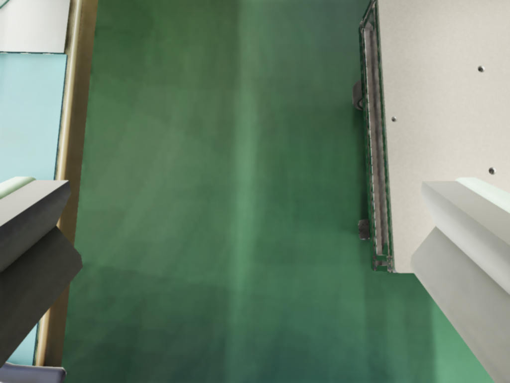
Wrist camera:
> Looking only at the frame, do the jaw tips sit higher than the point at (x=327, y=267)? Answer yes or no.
yes
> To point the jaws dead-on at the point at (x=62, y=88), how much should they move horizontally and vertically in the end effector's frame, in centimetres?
14.3 centimetres to the left, then 1.3 centimetres up
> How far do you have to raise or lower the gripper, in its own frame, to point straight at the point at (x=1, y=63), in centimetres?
3.1 centimetres up
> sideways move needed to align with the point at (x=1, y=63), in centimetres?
19.2 centimetres to the left
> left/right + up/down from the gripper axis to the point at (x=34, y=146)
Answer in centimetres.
16.1 centimetres to the left, then 2.7 centimetres down
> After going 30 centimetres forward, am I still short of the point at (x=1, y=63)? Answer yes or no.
no
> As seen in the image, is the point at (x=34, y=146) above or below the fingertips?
above
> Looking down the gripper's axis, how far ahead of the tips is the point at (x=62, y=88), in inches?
8.3 inches
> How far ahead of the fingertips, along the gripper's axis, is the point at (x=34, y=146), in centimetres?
19.0 centimetres
